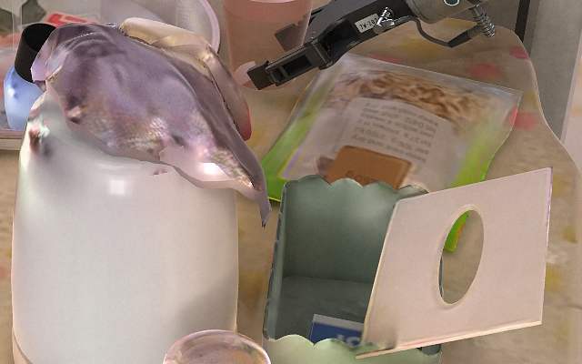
point (192, 166) vs point (534, 345) farther ... Point (534, 345)
the purple cap near (126, 89)–point (475, 15) distance ... 39.1cm
distance from camera to the green tissue box near (406, 232) ... 104.2cm
the purple cap near (126, 89) depth ... 91.7cm
point (376, 175) depth from viewpoint ... 122.1cm
line length point (406, 146) to the green tissue box near (406, 232) ... 21.3cm
